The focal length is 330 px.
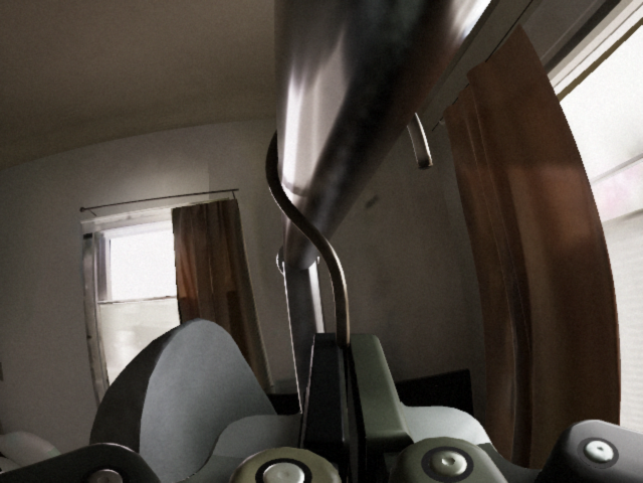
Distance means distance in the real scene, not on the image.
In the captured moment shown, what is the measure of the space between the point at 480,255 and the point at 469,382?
499mm

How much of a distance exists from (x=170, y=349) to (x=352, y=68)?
0.071 m

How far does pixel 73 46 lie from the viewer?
1.082 metres

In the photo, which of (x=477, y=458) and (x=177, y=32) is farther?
(x=177, y=32)

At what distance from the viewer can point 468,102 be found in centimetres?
109.7

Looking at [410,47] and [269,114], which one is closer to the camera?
[410,47]

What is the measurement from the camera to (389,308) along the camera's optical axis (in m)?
1.709

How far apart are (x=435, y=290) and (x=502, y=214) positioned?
92.8cm

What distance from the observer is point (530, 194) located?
0.854 m

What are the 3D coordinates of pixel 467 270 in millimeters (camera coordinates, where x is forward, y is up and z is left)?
(1717, -161, -824)

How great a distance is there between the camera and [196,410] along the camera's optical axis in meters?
0.085

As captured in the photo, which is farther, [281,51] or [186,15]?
[186,15]

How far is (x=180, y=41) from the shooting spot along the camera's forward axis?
1304 millimetres

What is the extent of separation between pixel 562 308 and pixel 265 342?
1322 millimetres

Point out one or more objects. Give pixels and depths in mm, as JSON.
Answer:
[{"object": "brown curtain", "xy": [520, 133], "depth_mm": 875}]

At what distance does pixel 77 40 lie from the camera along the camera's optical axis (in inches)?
41.68

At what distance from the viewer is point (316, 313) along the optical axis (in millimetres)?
216

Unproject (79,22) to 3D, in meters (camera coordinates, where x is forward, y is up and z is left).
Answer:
(0.964, 0.994, 1.099)
